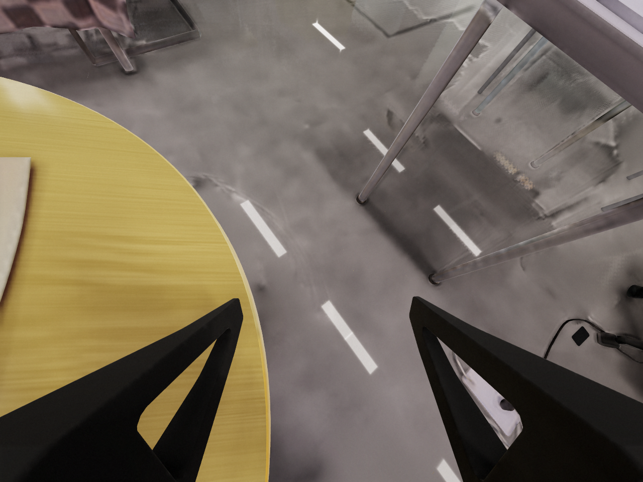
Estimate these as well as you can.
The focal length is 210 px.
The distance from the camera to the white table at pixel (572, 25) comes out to 12.8 inches.
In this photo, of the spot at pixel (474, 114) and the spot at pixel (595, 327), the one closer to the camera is the spot at pixel (595, 327).
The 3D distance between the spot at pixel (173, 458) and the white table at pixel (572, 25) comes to 25.4 inches.
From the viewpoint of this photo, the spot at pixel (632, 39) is 11.9 inches away.
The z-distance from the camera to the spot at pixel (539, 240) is 22.0 inches.
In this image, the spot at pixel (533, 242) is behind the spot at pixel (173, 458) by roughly 19.7 inches.
